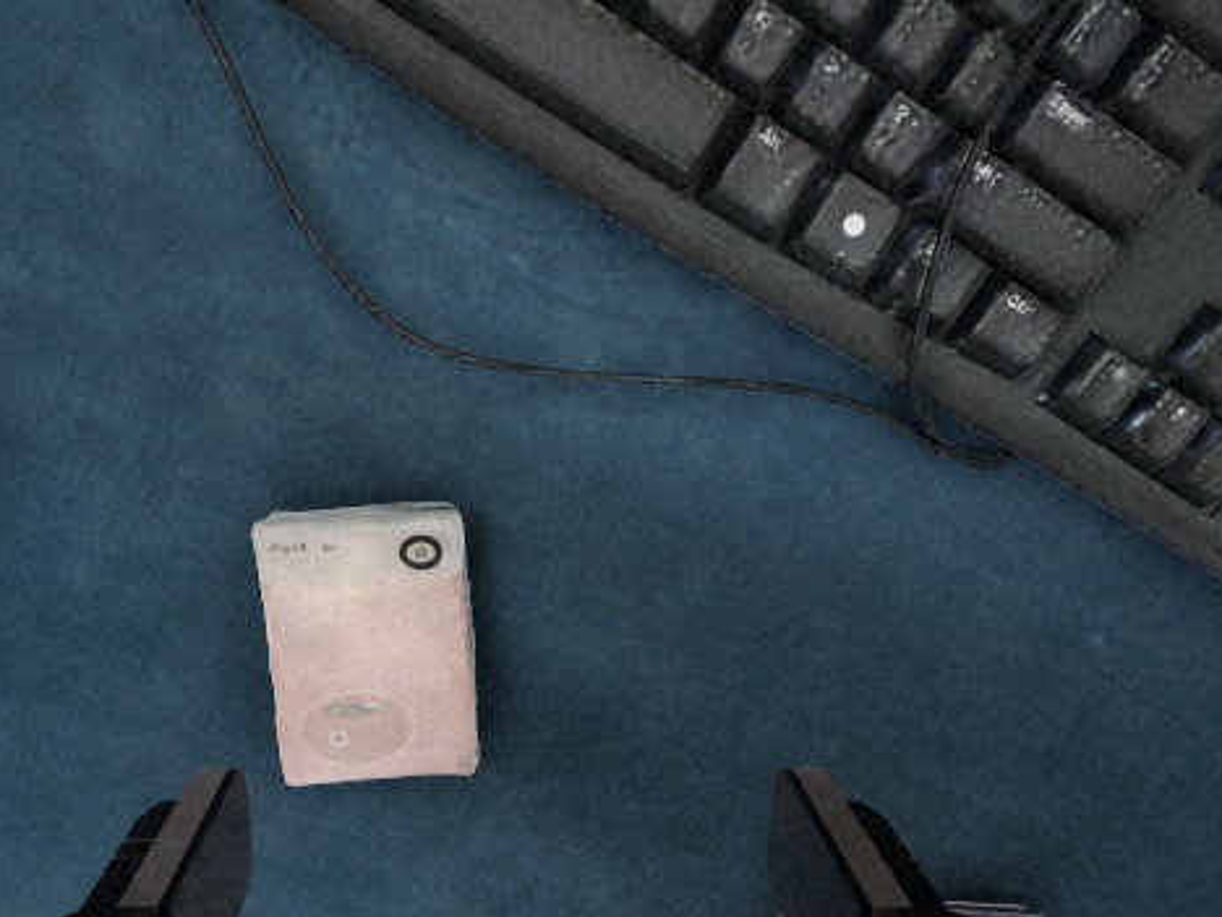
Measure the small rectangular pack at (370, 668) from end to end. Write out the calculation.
Physical size ≈ 7.4 cm
Endpoints: (357, 506), (379, 778)
Size in the image = √((379 − 357)² + (778 − 506)²) = 273 px
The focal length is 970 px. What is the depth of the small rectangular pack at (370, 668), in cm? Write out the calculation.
Depth = focal length × physical size ÷ size in the image = 970 × 7.4 ÷ 273 = 26.3 cm
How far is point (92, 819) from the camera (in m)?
0.298
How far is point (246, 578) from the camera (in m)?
0.274
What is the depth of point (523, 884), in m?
0.304
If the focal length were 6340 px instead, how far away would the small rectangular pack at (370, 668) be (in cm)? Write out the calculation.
Depth = focal length × physical size ÷ size in the image = 6340 × 7.4 ÷ 273 = 171.9 cm
